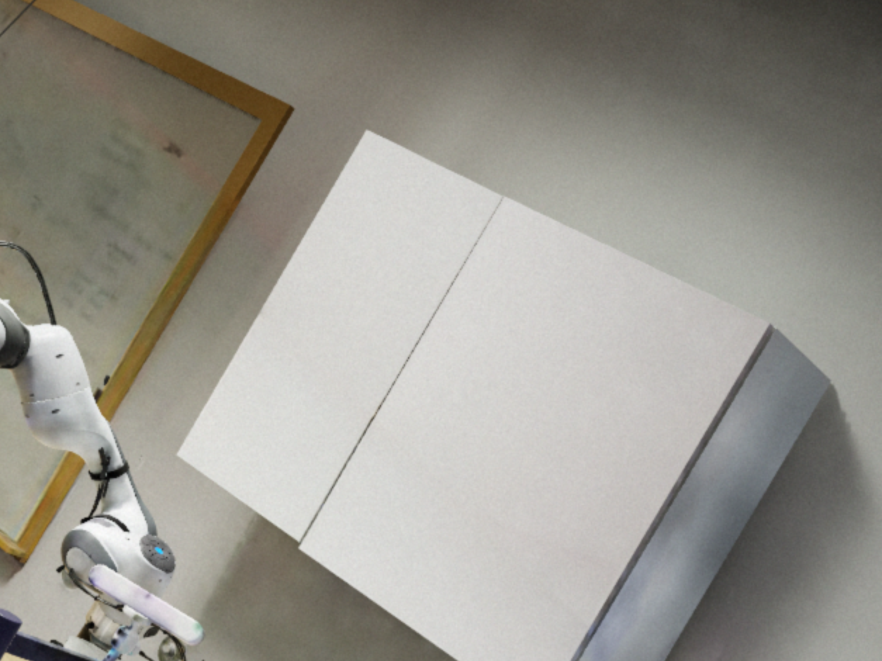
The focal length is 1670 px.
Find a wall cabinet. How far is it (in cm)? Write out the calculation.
Pixel: (457, 467)
Edge pixels: (419, 632), (639, 260)
Span in pixels = √((639 - 419)² + (632 - 260)²) = 432 px
True span ≈ 75.6 cm
Distance = focal length × true span / span in pixels = 1670 × 75.6 / 432 = 292.2 cm
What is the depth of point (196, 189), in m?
3.955
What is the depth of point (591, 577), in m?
2.790
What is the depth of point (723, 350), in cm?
278.1
